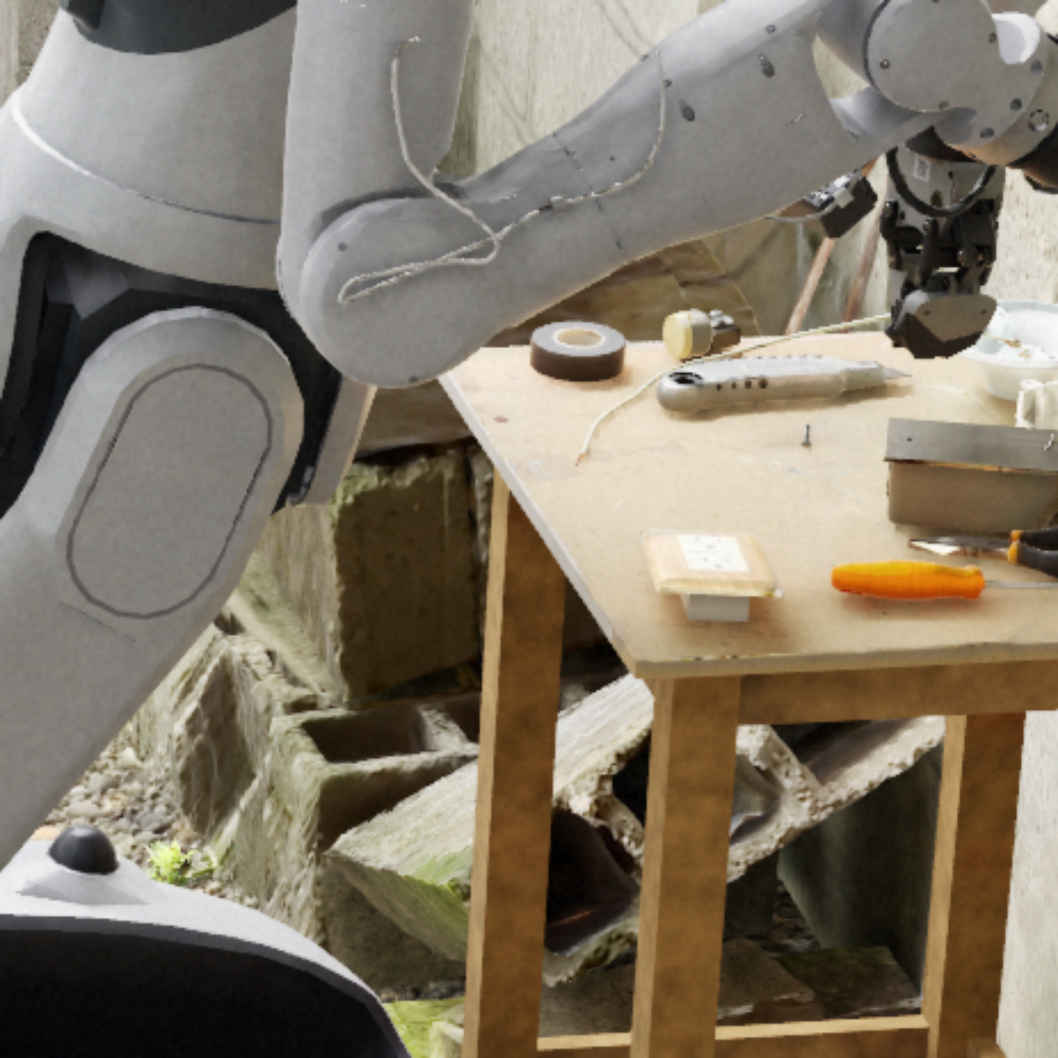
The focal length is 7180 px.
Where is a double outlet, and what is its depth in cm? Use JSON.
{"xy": [718, 558], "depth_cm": 413.0}
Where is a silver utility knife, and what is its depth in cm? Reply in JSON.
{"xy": [807, 371], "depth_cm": 443.4}
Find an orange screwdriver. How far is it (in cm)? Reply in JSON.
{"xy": [954, 581], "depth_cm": 415.0}
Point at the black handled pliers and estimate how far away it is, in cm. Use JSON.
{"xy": [1056, 547], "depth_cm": 422.5}
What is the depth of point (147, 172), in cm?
402.5
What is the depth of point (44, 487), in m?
4.08
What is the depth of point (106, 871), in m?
4.53
